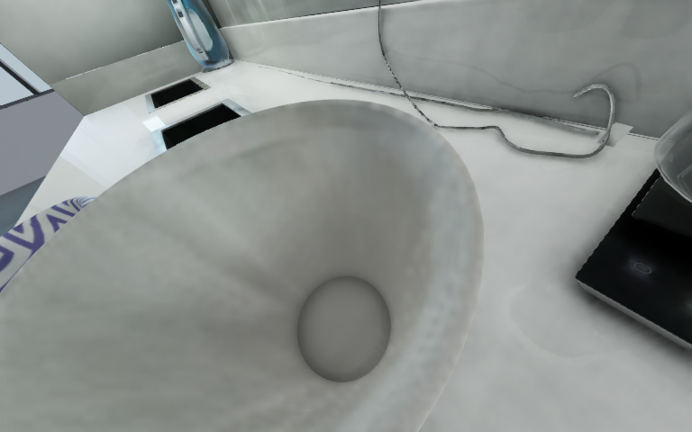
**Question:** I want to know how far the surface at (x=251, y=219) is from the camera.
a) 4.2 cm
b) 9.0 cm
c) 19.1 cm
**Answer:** b)

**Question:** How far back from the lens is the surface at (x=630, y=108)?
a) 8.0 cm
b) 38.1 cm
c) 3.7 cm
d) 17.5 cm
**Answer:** d)

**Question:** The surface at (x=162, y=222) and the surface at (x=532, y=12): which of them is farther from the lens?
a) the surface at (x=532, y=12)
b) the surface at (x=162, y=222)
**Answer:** a)

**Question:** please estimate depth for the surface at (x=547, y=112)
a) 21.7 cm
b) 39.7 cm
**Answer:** a)

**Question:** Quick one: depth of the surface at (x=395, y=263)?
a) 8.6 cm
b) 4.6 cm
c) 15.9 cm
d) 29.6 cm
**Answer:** a)

